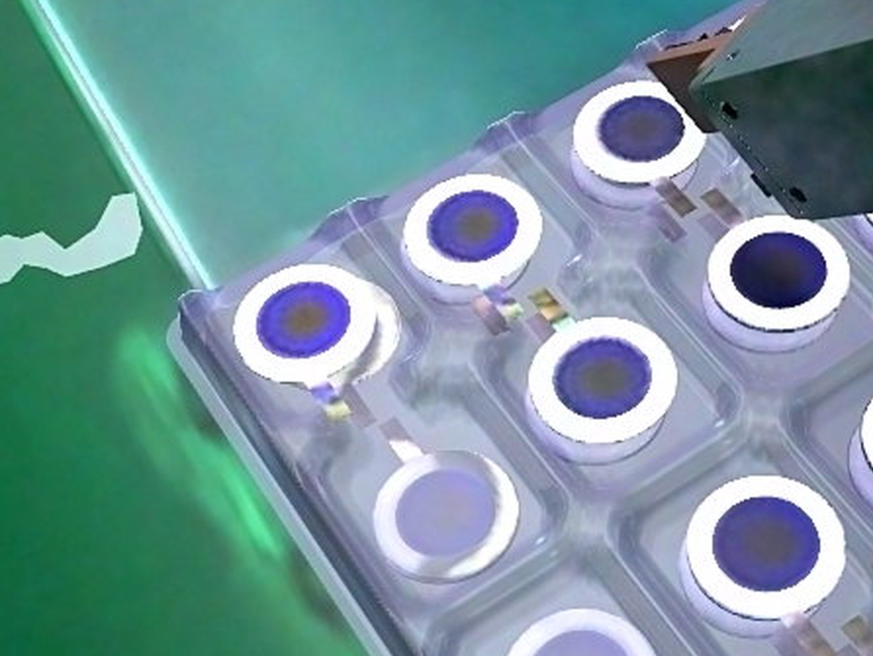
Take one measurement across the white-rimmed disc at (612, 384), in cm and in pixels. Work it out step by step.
Physical size ≈ 4.2 cm
Edge pixels: (536, 356), (669, 406)
Size in the image = √((669 − 536)² + (406 − 356)²) = 142 px
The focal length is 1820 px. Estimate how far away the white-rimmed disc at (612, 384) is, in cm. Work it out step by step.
Depth = focal length × physical size / size in the image = 1820 × 4.2 / 142 = 53.8 cm
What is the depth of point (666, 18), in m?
0.66
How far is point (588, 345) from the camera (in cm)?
52.9
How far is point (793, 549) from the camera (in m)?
0.48
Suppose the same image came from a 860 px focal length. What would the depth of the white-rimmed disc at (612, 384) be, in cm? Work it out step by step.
Depth = focal length × physical size / size in the image = 860 × 4.2 / 142 = 25.4 cm
